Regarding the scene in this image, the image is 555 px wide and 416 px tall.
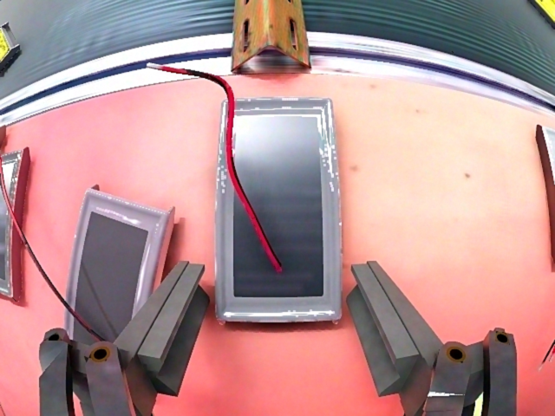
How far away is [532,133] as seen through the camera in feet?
0.466

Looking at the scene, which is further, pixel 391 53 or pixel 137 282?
pixel 391 53

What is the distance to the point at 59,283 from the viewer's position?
0.127m

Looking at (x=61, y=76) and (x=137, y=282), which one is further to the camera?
(x=61, y=76)

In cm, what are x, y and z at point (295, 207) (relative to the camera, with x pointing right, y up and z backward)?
(0.8, 0.0, -11.9)

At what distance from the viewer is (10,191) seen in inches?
4.80

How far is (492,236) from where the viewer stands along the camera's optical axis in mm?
130

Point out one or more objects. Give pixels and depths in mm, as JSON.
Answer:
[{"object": "brown slotted bar", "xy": [265, 23], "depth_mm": 127}, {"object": "red-black wire", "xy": [229, 143], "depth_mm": 91}]

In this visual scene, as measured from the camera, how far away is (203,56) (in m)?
0.158

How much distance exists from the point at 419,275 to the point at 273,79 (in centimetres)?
14.2

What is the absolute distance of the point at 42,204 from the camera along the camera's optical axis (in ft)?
0.442

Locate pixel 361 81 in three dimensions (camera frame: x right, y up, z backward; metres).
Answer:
(0.052, 0.080, -0.145)

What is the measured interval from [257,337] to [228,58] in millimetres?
167

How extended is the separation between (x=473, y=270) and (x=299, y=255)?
0.374ft

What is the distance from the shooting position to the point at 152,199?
0.135m

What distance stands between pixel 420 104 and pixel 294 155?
3.80 inches

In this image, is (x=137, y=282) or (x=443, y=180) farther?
(x=443, y=180)

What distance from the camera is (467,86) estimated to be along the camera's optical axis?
14.7 cm
